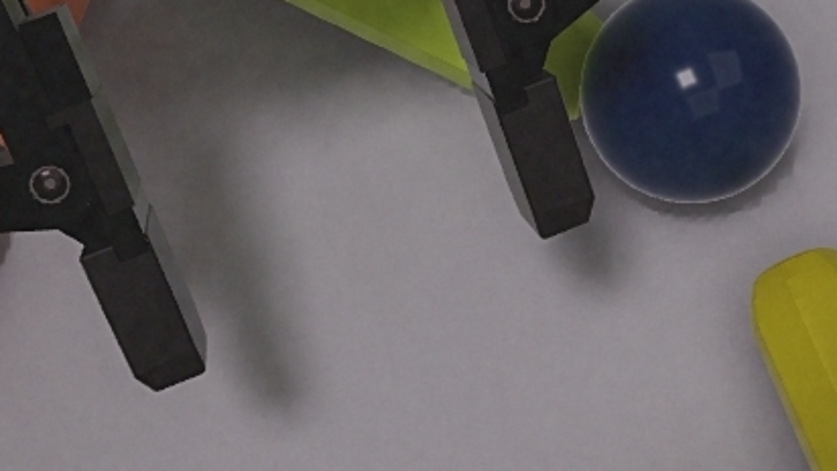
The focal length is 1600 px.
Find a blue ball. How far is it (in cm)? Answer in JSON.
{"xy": [701, 124], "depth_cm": 23.0}
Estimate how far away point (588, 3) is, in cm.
19.9
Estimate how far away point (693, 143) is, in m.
0.231
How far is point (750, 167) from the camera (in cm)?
23.6
